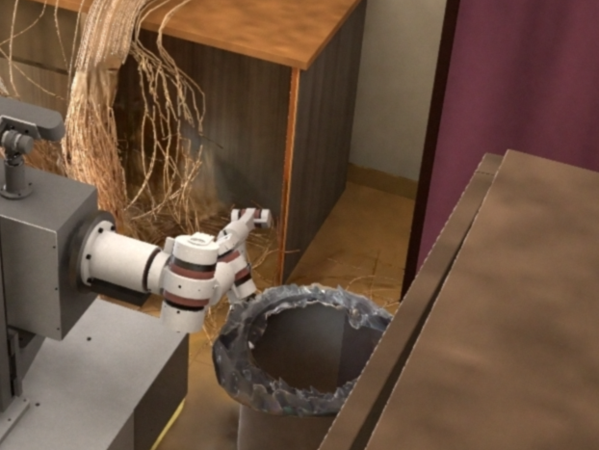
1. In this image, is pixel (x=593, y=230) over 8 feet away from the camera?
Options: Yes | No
No
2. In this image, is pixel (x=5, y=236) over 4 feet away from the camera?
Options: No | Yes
Yes
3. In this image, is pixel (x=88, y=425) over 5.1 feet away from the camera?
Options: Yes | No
Yes
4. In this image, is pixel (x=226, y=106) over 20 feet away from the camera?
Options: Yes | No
No
